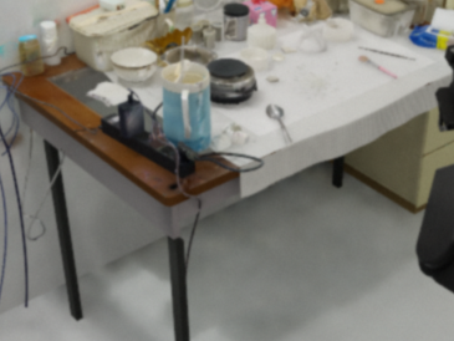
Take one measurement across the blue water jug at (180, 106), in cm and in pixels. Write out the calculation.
Actual size ≈ 9.9 cm
Opposite edges: (163, 107), (210, 105)
Apparent size = sqrt((210 - 163)^2 + (107 - 105)^2) = 47 px
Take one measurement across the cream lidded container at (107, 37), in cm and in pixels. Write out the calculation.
Actual size ≈ 21.7 cm
Opposite edges: (76, 50), (156, 19)
Apparent size = sqrt((156 - 76)^2 + (50 - 19)^2) = 86 px
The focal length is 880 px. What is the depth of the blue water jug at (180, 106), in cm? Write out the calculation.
Distance from the camera = focal length * actual size / apparent size = 880 * 9.9 / 47 = 185.4 cm
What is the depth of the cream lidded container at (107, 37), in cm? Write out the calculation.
Distance from the camera = focal length * actual size / apparent size = 880 * 21.7 / 86 = 222.0 cm
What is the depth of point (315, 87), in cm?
221.0
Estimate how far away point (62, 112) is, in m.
1.985
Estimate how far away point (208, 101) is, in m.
1.894
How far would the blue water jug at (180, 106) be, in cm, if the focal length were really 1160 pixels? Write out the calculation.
Distance from the camera = focal length * actual size / apparent size = 1160 * 9.9 / 47 = 244.3 cm
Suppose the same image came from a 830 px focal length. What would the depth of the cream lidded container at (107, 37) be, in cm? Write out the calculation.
Distance from the camera = focal length * actual size / apparent size = 830 * 21.7 / 86 = 209.4 cm
